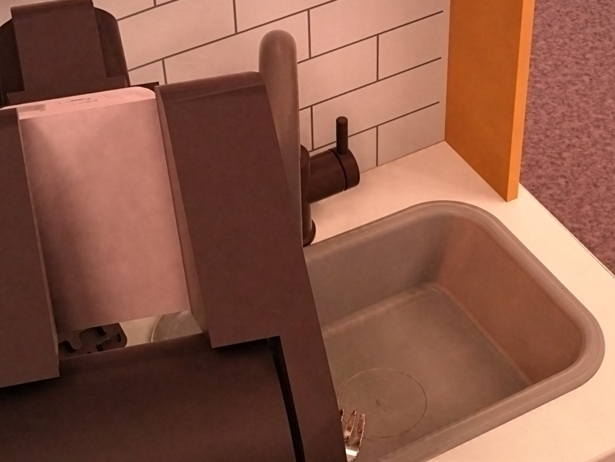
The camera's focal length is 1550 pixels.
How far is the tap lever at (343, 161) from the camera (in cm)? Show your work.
Physical size ≈ 4.2 cm
Edge pixels: (336, 128), (349, 189)
Apparent size = √((349 − 336)² + (189 − 128)²) = 62 px
Depth = focal length × physical size / apparent size = 1550 × 4.2 / 62 = 105.0 cm
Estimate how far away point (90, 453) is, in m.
0.346
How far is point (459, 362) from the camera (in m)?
1.012
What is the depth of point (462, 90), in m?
1.031
